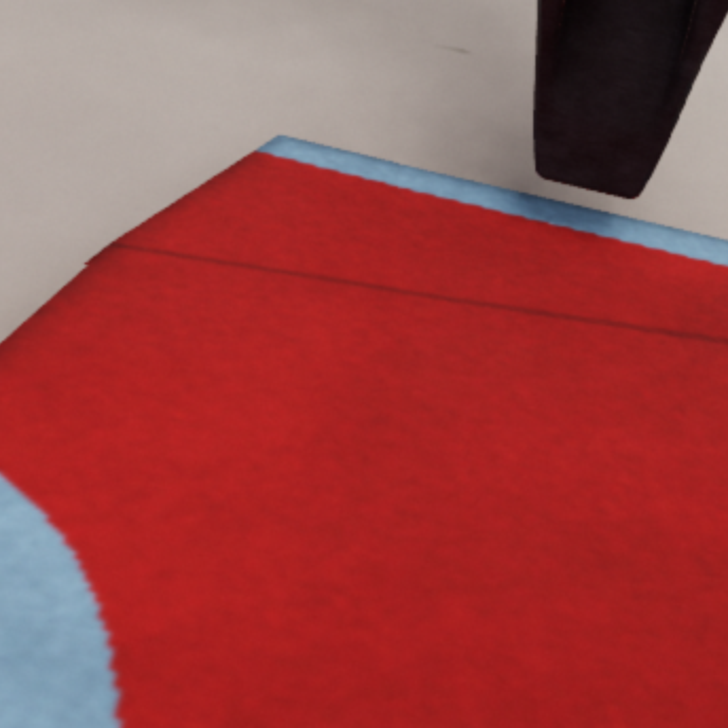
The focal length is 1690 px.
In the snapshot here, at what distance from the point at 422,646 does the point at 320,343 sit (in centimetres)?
8.1

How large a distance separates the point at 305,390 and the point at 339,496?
30mm

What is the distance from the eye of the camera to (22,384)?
9.93 inches

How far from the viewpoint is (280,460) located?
0.801ft

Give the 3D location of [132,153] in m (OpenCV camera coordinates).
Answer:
(-0.047, -0.043, 0.354)

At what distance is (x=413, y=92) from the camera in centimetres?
42.2

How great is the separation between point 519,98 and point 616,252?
4.24 inches

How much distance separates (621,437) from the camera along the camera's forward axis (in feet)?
0.874

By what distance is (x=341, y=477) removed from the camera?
243 mm

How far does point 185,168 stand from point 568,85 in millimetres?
83

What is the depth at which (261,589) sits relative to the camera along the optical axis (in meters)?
0.215

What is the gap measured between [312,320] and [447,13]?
22.9 centimetres

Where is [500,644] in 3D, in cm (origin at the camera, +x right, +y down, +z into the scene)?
(1.7, 3.5, 21.2)

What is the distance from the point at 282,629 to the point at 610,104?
14.7 centimetres

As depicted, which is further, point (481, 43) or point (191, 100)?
point (481, 43)

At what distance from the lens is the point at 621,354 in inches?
11.56

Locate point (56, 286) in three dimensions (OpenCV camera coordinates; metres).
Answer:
(-0.052, -0.013, 0.294)

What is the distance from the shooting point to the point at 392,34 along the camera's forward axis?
0.464m

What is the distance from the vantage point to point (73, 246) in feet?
1.016
